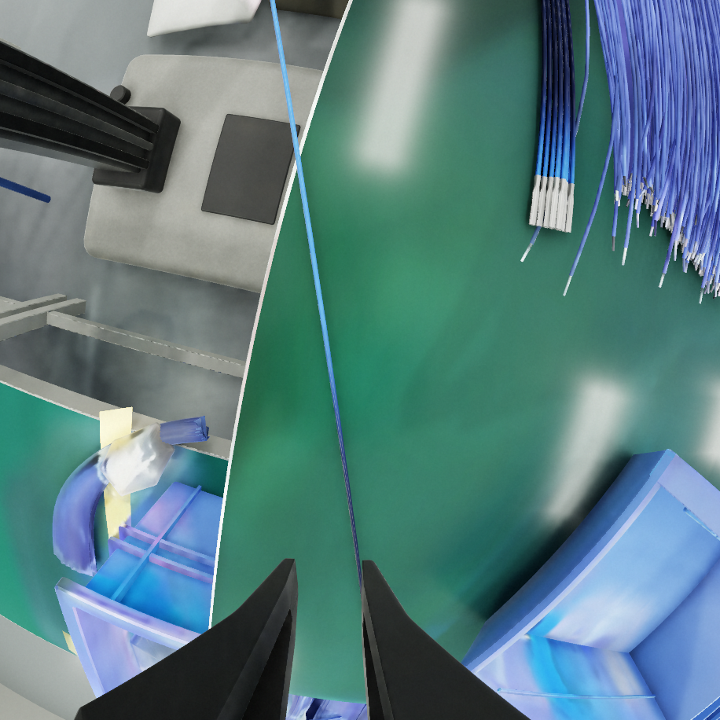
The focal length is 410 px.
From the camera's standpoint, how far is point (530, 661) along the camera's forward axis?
0.502 ft

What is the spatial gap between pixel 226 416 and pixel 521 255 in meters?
1.001

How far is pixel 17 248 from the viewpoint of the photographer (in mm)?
871

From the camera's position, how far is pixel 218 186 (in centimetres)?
68.7

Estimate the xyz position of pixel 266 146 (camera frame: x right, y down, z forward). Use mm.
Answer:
(-172, -396, 670)

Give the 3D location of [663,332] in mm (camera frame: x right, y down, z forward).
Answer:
(124, -12, 135)

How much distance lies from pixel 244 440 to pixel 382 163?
106 millimetres

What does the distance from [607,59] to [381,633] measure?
190mm

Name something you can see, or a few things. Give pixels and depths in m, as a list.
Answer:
- blue wires (626, 97): 0.105 m

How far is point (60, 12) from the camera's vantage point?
0.670 m

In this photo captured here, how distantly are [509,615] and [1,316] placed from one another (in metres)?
1.038

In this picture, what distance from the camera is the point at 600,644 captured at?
18.6 cm

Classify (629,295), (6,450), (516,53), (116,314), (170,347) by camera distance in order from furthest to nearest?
(116,314) → (170,347) → (6,450) → (629,295) → (516,53)

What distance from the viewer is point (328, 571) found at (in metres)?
0.159

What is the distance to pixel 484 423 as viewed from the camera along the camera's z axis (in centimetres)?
14.2

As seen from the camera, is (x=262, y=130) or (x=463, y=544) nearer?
(x=463, y=544)

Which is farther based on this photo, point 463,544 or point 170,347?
point 170,347

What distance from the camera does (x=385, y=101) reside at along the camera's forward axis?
11.2cm
